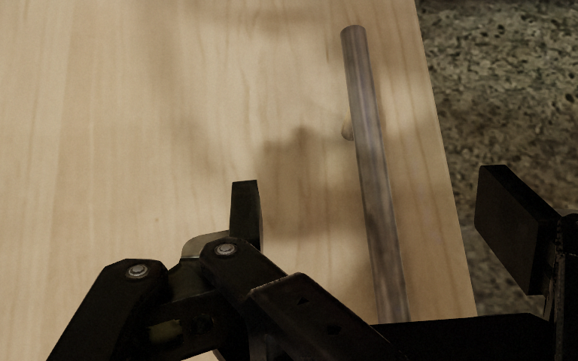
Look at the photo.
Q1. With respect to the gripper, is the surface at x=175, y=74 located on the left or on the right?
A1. left

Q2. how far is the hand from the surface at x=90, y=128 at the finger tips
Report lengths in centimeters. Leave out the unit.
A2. 14

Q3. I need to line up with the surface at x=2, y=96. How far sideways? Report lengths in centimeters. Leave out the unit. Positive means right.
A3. -15

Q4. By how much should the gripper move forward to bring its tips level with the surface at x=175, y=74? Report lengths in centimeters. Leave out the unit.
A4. 11

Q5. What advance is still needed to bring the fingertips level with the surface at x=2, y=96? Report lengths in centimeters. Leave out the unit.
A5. 10

